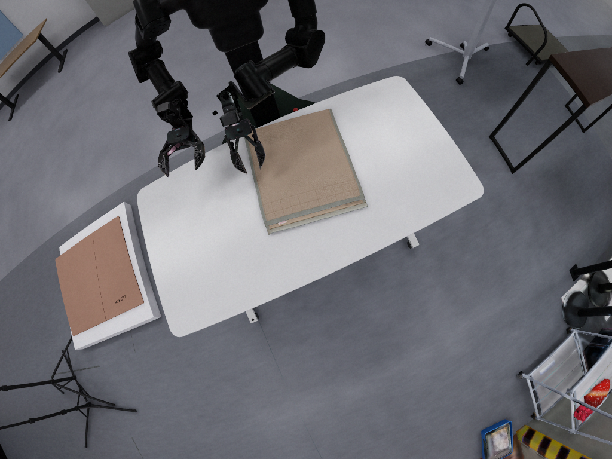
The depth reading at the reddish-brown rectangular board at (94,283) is one hundred sixty-six centimetres.
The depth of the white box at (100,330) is one hundred fifty-eight centimetres.
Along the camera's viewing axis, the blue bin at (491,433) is one hundred twenty-one centimetres out.
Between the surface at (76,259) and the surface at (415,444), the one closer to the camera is the surface at (415,444).
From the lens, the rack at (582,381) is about eighty-eight centimetres away.
